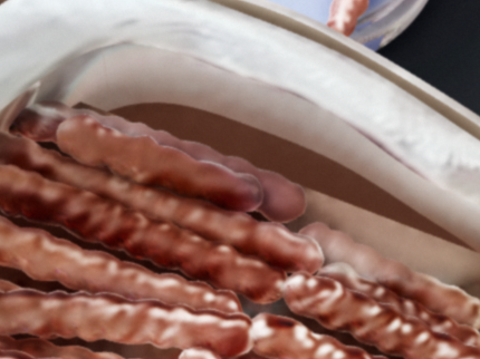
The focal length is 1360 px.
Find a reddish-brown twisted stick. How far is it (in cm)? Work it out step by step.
Pixel: (222, 260)
Endpoints: (110, 249), (124, 207)
Span in pixels = √((124 - 110)² + (249 - 207)²) = 44 px
Physical span ≈ 1.7 cm
Distance from the camera = focal length × physical span / span in pixels = 1360 × 1.7 / 44 = 52.5 cm
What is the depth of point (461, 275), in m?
0.55
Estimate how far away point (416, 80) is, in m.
0.49
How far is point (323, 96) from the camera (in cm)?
49.2
